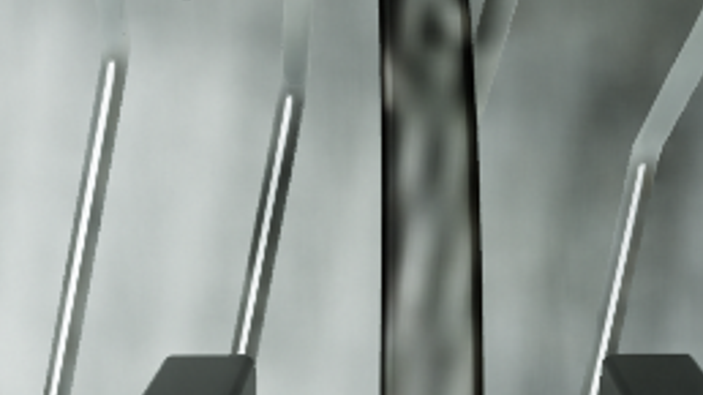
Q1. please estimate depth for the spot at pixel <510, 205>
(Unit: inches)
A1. 8.8

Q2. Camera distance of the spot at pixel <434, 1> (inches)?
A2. 6.9

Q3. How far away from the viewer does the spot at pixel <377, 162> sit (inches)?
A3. 8.8

